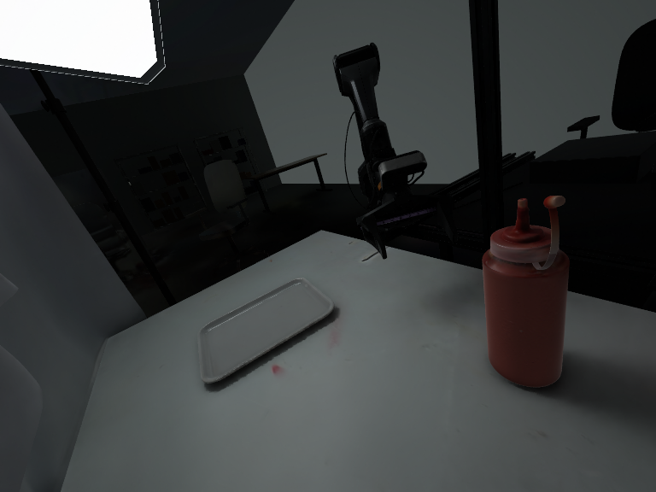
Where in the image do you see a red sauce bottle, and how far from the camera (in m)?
(534, 303), 0.246 m

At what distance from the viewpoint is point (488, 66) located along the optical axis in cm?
45.2

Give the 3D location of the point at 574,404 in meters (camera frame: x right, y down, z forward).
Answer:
(0.249, 0.160, 0.268)

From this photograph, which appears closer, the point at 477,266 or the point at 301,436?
the point at 301,436

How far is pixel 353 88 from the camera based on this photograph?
566 mm

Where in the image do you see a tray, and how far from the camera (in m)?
(285, 314), 0.546 m

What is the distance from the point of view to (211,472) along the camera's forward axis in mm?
307

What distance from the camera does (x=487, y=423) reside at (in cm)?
27.4

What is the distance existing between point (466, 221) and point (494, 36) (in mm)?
415

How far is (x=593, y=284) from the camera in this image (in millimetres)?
669

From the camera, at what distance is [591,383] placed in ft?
0.92

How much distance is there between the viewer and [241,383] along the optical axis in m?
0.42

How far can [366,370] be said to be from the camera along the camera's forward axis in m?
0.37

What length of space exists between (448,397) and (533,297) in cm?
15.3

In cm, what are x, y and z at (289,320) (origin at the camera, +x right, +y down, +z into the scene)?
(-7.7, 14.8, 52.4)

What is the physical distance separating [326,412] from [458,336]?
21.2cm

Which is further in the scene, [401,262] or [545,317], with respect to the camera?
[401,262]

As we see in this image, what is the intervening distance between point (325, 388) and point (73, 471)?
0.36 m

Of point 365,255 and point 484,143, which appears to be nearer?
point 484,143
